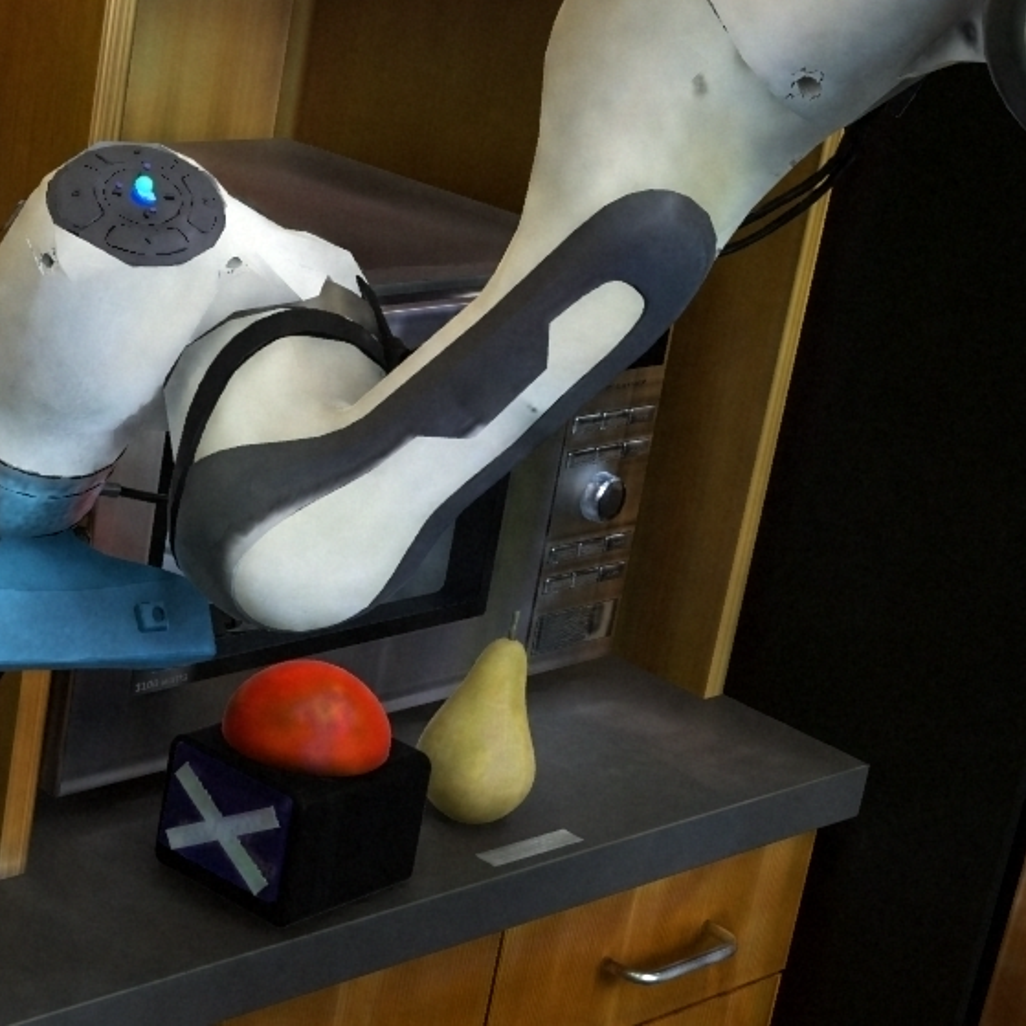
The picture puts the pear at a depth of 1.6 m.
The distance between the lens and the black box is 1.4 m.
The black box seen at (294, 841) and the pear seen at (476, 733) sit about 0.2 m from each other.
